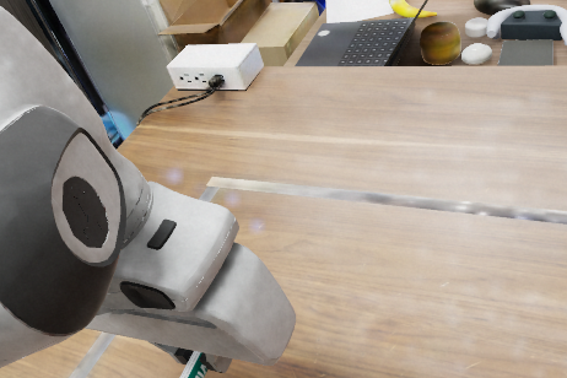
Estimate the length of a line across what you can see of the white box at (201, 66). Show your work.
Real span ≈ 15.8 cm
Endpoints: (166, 66), (263, 66)
Span in the image = 263 - 166 = 97 px
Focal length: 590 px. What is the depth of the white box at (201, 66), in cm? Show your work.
Depth = focal length * real span / span in the image = 590 * 15.8 / 97 = 96.1 cm
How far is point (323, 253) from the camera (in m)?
0.64
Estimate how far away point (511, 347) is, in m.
0.50
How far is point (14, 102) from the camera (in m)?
0.27
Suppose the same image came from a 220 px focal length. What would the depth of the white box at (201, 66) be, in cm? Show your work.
Depth = focal length * real span / span in the image = 220 * 15.8 / 97 = 35.8 cm
